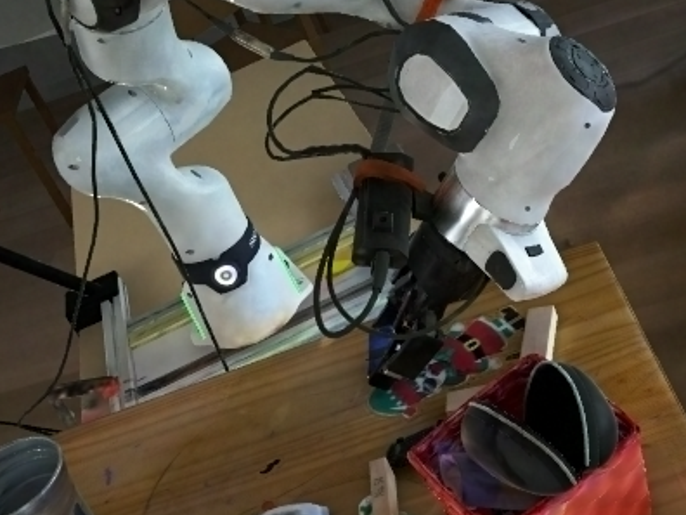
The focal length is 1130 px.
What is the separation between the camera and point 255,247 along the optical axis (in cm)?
152.5

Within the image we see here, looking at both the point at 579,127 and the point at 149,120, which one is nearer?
the point at 579,127

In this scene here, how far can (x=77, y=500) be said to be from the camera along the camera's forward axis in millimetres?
948

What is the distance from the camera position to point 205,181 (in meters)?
1.463

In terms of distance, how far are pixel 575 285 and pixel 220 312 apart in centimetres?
61.6

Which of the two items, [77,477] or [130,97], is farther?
[130,97]

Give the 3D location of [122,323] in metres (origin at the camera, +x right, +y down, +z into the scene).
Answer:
(-0.344, 0.103, 1.769)

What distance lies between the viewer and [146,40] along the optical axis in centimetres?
126.9

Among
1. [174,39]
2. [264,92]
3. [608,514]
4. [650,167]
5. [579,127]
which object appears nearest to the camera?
[608,514]

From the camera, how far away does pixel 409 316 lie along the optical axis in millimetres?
996

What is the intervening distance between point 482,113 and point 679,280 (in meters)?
1.731

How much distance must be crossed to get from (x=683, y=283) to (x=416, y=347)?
64.90 inches

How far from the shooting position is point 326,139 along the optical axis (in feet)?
6.873

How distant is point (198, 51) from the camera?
1.420 m

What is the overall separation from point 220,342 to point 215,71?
0.377 metres

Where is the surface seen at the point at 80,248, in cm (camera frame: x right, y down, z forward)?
(-48.4, -1.6, 210.4)

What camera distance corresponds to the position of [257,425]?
3.510 ft
